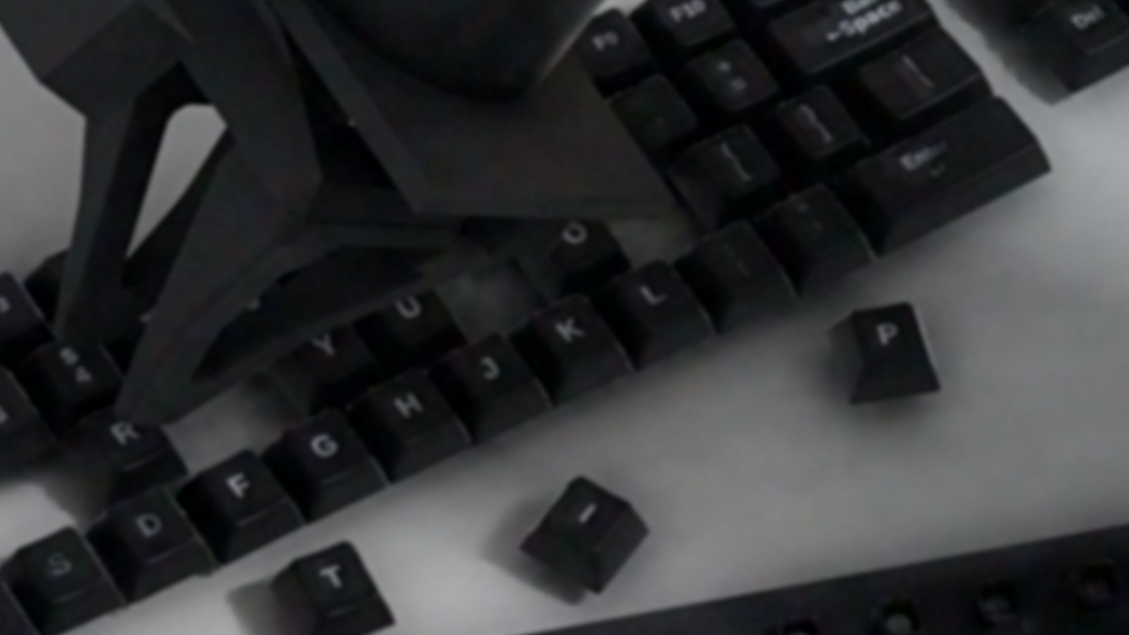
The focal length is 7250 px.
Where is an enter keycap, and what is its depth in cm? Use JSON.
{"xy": [1000, 142], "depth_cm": 140.6}
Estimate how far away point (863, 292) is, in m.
1.40
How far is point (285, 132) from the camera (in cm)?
127.7
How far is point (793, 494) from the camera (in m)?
1.38
